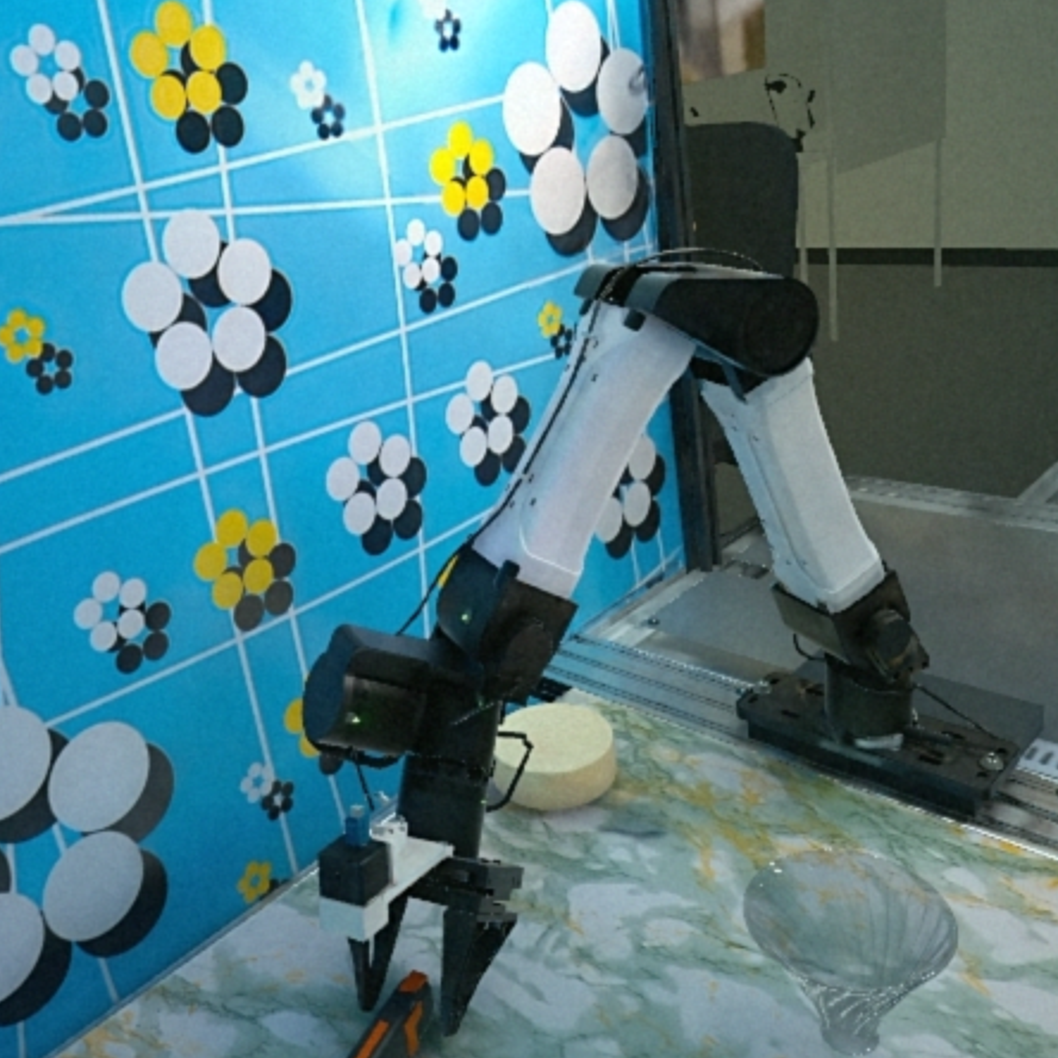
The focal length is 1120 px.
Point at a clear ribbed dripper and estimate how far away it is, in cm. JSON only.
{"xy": [820, 935], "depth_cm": 66.2}
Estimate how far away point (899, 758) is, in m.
0.837
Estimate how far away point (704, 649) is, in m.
1.078
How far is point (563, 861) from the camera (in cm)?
82.8
